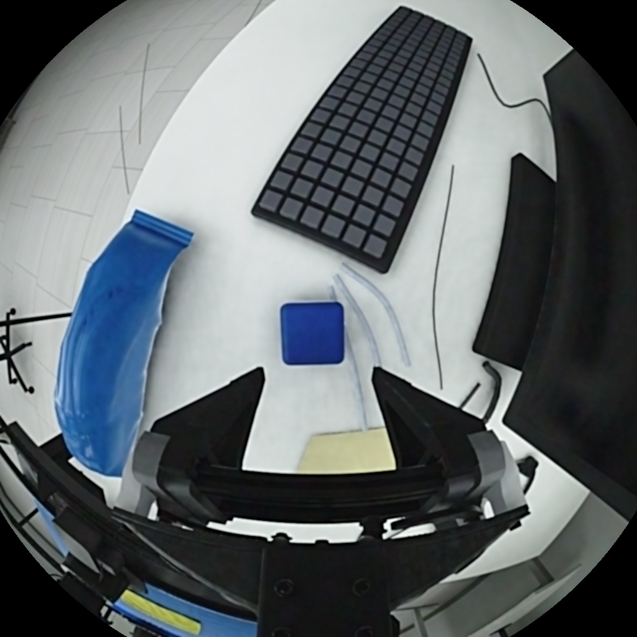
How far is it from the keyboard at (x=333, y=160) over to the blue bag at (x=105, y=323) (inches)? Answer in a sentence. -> The straight-line distance between the keyboard at (x=333, y=160) and the blue bag at (x=105, y=323) is 8.4 in.
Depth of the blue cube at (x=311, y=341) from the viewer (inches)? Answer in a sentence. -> Measured from the camera, the blue cube at (x=311, y=341) is 7.0 in away.
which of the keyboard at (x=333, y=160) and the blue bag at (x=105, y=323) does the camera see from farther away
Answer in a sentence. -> Between the keyboard at (x=333, y=160) and the blue bag at (x=105, y=323), the greater distance from the camera belongs to the keyboard.
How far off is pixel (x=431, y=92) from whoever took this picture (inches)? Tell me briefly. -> The camera sees pixel (x=431, y=92) at a depth of 7.1 in.
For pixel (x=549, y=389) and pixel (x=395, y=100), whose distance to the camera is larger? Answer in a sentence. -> Between pixel (x=549, y=389) and pixel (x=395, y=100), the object deeper in the scene is pixel (x=395, y=100).
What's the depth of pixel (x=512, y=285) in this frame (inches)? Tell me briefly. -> From the lens, pixel (x=512, y=285) is about 7.7 in away.
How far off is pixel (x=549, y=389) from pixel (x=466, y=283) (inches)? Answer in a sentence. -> The direct distance between pixel (x=466, y=283) and pixel (x=549, y=389) works out to 5.0 in.
